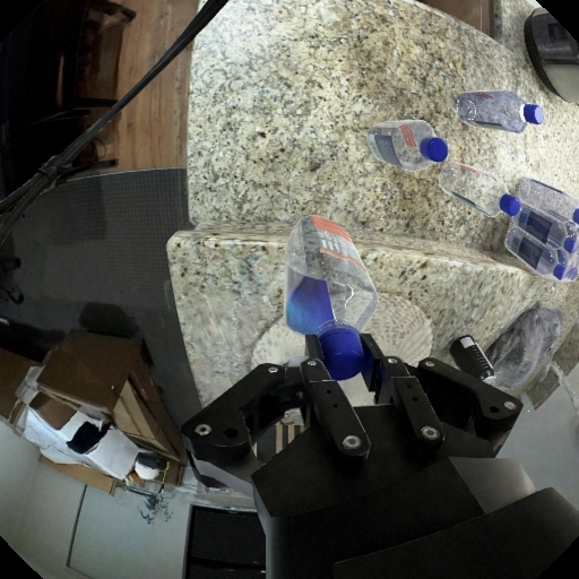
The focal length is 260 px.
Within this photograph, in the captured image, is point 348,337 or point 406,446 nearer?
point 406,446

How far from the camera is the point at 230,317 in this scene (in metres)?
0.43

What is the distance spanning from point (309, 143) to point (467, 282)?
14.53 inches

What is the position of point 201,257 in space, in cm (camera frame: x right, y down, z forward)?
(-12.7, -4.7, 36.4)

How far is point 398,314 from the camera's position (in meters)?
0.43

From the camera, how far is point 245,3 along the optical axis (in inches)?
9.18

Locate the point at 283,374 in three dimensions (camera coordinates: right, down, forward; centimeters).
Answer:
(-0.3, 3.8, 11.2)

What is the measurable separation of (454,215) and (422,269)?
0.19 meters

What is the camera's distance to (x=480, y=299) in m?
0.42

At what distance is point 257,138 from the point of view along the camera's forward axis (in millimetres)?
376

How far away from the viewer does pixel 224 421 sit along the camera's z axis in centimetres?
7.9

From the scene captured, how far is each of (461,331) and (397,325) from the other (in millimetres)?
177

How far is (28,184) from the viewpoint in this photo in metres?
0.07

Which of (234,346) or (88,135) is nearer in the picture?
(88,135)

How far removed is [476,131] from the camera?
34.8cm

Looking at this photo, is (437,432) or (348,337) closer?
(437,432)

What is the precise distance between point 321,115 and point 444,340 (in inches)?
19.50
